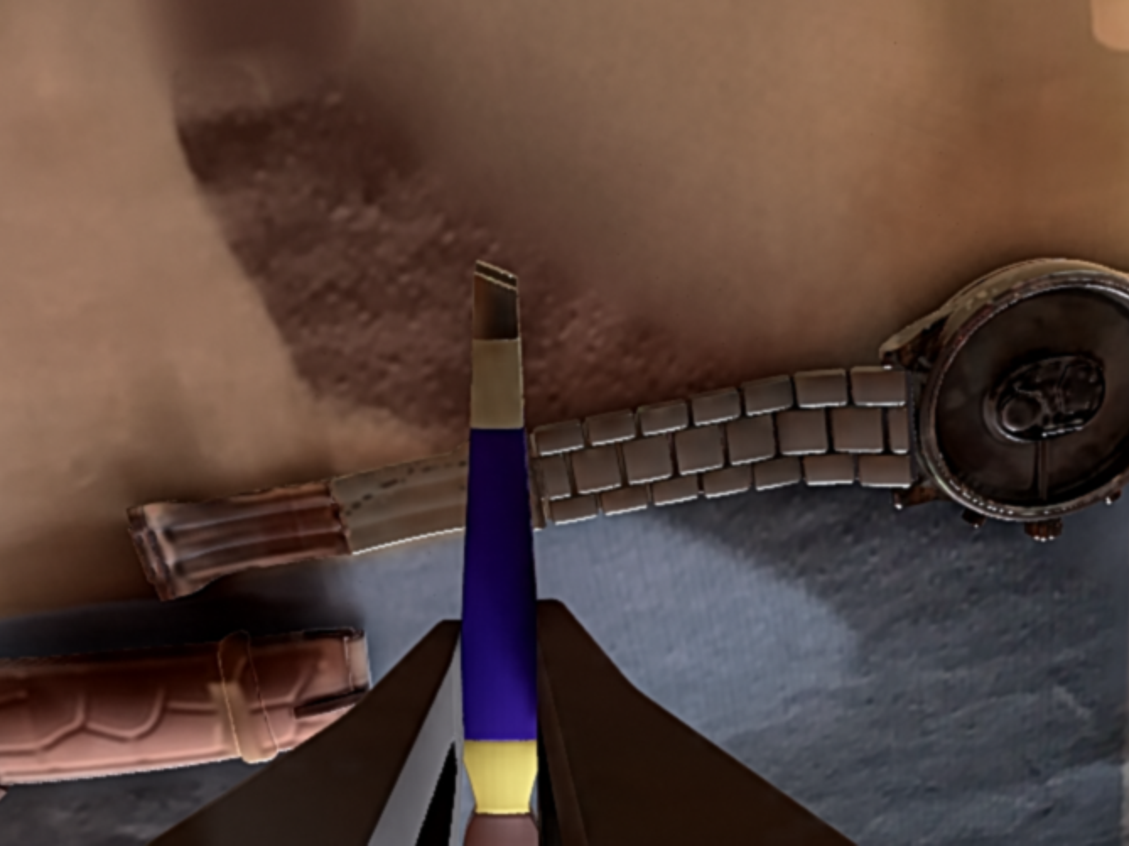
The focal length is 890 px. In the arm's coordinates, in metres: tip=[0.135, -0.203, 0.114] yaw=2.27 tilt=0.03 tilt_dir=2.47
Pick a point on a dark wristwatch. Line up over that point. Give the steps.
Dark wristwatch: pixel (1018, 394)
Spot straight below the gripper: (500, 493)
Offset right in the picture ≈ 0.084 m
Offset up in the picture ≈ 0.021 m
Picture right, in the arm's axes = (cos(yaw), sin(yaw)) = (cos(2.27), sin(2.27)) = (-0.644, 0.765)
Picture up, in the arm's axes = (-sin(yaw), cos(yaw)) = (-0.765, -0.644)
Move = offset right × picture right + offset up × picture up = 0.084 × (-0.644, 0.765) + 0.021 × (-0.765, -0.644) = (-0.070, 0.051) m
Goal = tip + move = (0.135, -0.203) + (-0.070, 0.051) = (0.065, -0.152) m
Distance to move = √((-0.070)² + 0.051²) = 0.087 m
Already lined up (within 0.02 m)? 0.087 ≥ 0.02, so no
